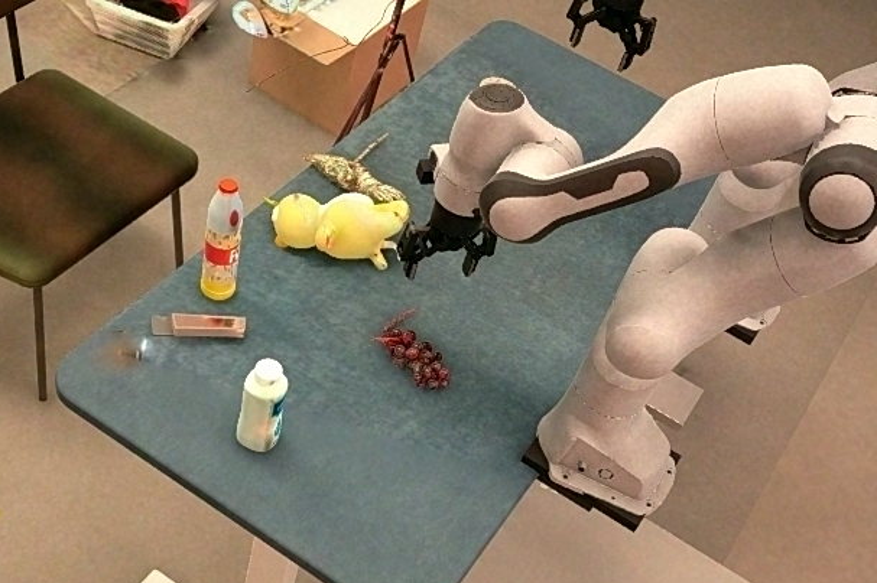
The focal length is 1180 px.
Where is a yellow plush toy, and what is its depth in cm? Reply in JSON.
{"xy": [353, 218], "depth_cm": 198.5}
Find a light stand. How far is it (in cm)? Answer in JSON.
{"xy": [386, 51], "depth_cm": 258.6}
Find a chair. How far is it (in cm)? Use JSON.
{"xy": [65, 189], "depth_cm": 262.3}
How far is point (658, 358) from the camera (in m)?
1.523
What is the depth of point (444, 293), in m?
2.048
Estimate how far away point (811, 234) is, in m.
1.402
